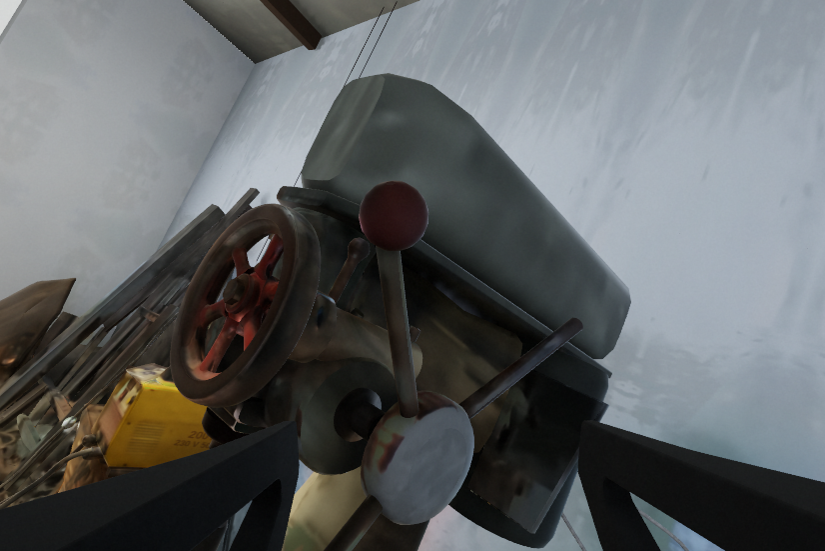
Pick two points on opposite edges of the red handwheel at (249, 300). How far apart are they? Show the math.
True size ≈ 12.9 cm
Edge pixels: (198, 403), (294, 211)
Apparent size = √((294 - 198)² + (403 - 211)²) = 215 px
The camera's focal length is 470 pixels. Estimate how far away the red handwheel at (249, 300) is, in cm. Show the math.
Distance from the camera = focal length × true size / apparent size = 470 × 12.9 / 215 = 28.2 cm
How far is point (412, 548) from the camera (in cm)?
57.6
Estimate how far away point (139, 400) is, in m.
1.356
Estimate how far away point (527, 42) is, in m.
1.533
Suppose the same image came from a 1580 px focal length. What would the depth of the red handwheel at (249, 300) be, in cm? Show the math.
Distance from the camera = focal length × true size / apparent size = 1580 × 12.9 / 215 = 94.8 cm
